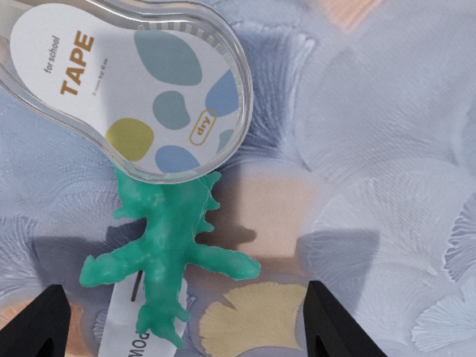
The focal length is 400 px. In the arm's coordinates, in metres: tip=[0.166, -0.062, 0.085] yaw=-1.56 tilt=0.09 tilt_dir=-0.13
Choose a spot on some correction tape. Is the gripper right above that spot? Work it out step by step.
Correction tape: pixel (87, 60)
Spot straight below the gripper: (188, 240)
Error right in the image ≈ -0.020 m
Error up in the image ≈ 0.066 m
Image right, in the arm's axes = (cos(yaw), sin(yaw)) = (cos(-1.56), sin(-1.56)) = (0.011, -1.000)
Image up, in the arm's axes = (-sin(yaw), cos(yaw)) = (1.000, 0.011)
Move = error right * image right + error up * image up = -0.020 * (0.011, -1.000) + 0.066 * (1.000, 0.011) = (0.066, 0.021) m
New position = tip + move = (0.166, -0.062) + (0.066, 0.021) = (0.232, -0.041) m
Distance to move = sqrt(0.066^2 + 0.021^2) = 0.069 m
Lined up (within 0.02 m)? 0.069 >= 0.02, so no
